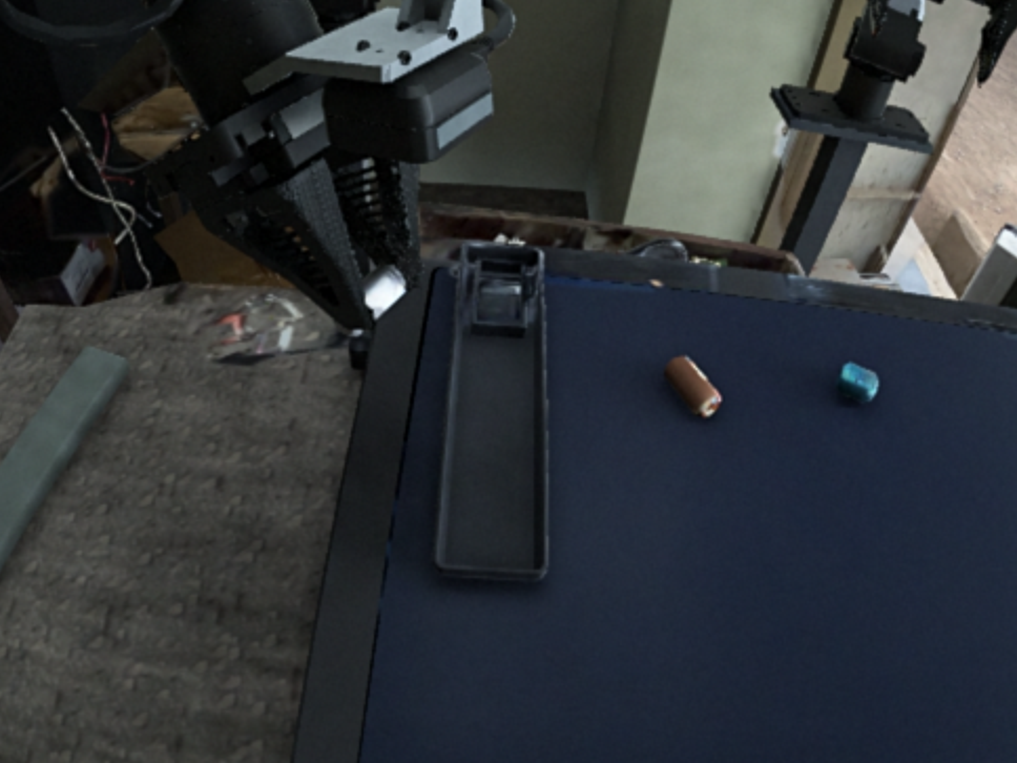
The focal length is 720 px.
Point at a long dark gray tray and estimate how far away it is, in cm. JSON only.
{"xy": [501, 524], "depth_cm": 31.1}
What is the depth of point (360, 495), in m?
0.319
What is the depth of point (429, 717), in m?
0.255
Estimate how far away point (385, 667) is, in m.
0.268
